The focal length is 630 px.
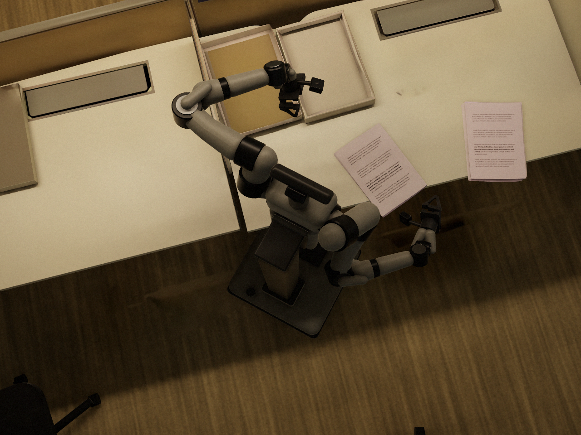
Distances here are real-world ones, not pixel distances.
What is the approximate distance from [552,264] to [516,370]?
557 mm

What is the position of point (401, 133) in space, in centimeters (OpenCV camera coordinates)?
(41.8, -31.9, 236.8)

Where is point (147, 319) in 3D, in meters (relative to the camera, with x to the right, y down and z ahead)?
(-0.701, 0.501, 3.060)

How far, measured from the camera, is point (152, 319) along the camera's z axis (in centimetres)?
306.0

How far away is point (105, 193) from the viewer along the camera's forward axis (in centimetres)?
231.2

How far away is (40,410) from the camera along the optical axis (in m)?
2.327

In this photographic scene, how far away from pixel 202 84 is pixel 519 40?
136.7cm

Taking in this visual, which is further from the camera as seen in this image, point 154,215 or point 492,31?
point 492,31

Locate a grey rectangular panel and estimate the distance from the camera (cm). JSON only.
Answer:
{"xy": [496, 10], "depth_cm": 248.2}

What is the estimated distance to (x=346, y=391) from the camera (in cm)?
297.9

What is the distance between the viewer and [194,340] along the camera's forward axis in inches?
119.57

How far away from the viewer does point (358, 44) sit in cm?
245.1

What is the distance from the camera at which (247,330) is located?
304.6cm

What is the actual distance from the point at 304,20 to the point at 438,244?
1.337 m

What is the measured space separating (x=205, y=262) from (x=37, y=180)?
1018 mm

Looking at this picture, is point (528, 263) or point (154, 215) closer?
point (154, 215)

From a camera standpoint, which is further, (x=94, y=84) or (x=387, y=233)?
(x=387, y=233)

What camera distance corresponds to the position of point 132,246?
7.436ft
